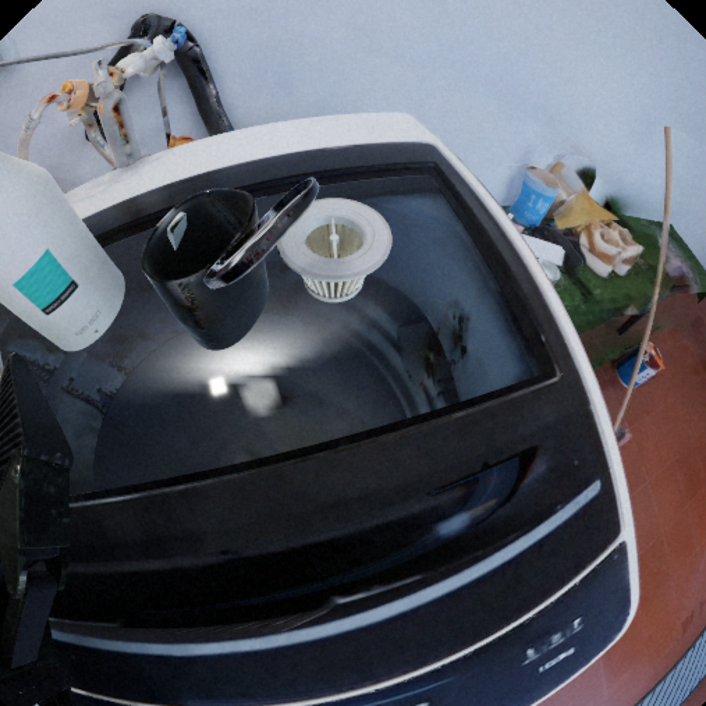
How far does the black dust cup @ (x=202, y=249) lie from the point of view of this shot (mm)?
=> 179 millimeters
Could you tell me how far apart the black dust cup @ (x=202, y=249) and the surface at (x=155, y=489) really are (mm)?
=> 141 millimeters
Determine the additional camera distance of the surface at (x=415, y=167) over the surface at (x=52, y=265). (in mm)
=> 143 millimeters
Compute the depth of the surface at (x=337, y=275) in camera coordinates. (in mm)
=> 163 millimeters
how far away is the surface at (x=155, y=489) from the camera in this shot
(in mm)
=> 152 millimeters
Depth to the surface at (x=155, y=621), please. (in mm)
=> 140 millimeters
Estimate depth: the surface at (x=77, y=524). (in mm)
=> 132 millimeters
